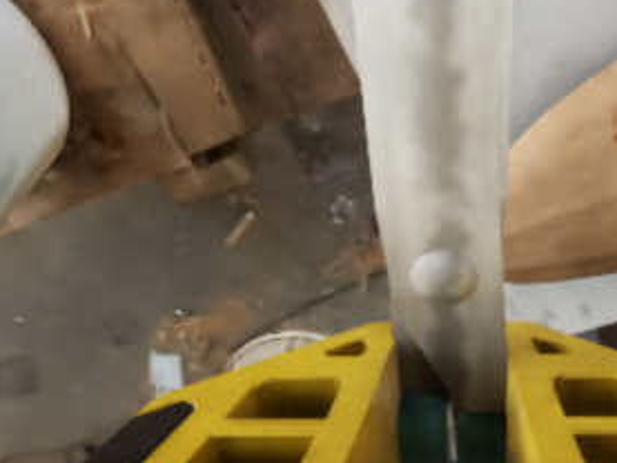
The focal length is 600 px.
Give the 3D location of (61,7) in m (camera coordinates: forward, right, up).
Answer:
(0.456, -0.159, 0.154)

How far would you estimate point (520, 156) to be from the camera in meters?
0.168

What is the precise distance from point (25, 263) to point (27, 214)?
0.621 metres

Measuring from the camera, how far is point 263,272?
1.090m

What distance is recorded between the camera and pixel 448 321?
0.079 m

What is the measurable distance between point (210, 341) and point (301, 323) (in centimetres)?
17.3

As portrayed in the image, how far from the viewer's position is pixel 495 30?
2.29 inches

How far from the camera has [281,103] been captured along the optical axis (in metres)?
0.462

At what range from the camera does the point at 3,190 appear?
42.1cm

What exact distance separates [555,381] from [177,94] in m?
0.439

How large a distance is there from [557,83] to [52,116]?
0.390 meters

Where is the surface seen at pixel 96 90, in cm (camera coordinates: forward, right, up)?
(48.8, -14.6, 10.6)

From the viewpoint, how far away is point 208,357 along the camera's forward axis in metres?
1.218

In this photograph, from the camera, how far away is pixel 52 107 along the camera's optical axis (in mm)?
470

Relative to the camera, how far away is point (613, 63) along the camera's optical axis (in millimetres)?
156

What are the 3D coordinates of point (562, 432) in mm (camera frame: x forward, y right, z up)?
(57, 26, -20)
